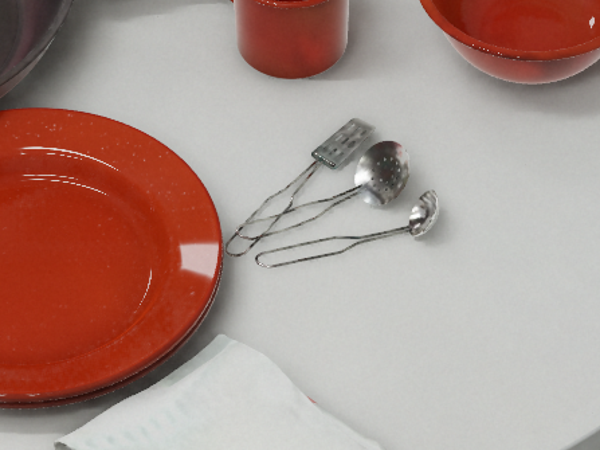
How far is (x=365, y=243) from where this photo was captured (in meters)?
2.674

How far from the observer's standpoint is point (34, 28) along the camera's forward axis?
2800 mm

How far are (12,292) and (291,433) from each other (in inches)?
8.95

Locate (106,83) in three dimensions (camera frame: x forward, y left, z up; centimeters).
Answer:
(277.8, 13.6, 9.9)

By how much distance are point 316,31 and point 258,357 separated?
0.290 m

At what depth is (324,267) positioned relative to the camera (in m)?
2.660

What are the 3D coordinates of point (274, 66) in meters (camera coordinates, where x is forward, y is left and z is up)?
(2.769, 0.018, 0.111)

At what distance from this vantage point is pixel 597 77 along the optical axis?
9.115ft

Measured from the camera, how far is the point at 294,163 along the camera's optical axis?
272.5 centimetres

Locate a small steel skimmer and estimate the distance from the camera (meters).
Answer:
(369, 194), 2.700 meters

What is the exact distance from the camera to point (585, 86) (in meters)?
2.772

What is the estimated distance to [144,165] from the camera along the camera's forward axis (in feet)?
8.808

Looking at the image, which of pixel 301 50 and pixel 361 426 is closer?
pixel 361 426

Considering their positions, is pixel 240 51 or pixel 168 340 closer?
pixel 168 340

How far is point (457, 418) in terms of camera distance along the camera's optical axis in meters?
2.571

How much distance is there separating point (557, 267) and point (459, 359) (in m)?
0.105

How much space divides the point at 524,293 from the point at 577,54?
181mm
